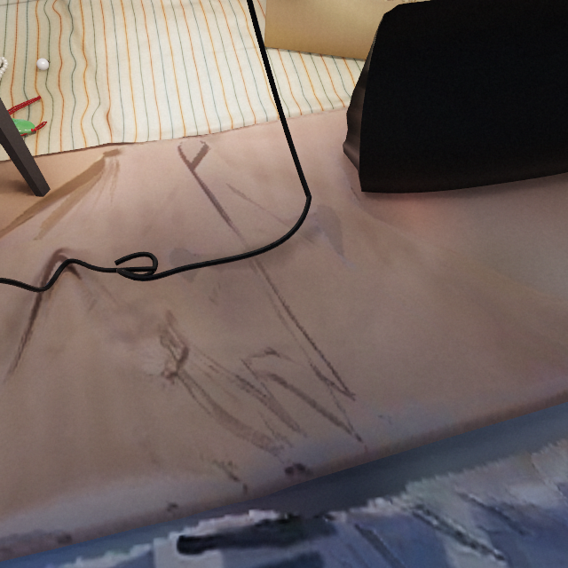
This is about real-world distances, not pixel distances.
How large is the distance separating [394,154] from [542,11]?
0.402 ft

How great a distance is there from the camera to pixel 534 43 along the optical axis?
0.434 meters

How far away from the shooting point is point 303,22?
57.2cm

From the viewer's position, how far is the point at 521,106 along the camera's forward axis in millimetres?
455

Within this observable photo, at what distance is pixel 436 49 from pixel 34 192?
0.282 meters

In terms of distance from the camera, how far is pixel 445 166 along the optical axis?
1.535ft

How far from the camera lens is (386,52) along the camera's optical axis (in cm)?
41.3

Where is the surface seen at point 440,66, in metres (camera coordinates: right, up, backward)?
(0.098, 0.136, -0.428)

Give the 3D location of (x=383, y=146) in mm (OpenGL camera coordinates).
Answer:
(66, 90, -451)

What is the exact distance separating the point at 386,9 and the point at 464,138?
159mm

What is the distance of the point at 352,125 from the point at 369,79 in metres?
0.046

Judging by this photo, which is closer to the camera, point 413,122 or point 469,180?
point 413,122

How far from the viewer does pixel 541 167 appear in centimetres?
49.3

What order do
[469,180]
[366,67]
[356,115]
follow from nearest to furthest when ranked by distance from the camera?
[366,67], [356,115], [469,180]

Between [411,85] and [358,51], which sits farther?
[358,51]

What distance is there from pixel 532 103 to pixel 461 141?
53mm

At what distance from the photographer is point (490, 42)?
0.426 metres

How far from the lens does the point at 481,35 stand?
1.381 feet

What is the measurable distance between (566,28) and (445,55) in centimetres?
8.2

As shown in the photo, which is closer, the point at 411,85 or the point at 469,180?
the point at 411,85

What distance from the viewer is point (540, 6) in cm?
41.3

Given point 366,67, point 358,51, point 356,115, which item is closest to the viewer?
point 366,67

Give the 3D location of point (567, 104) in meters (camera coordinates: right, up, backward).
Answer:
(0.192, 0.122, -0.462)
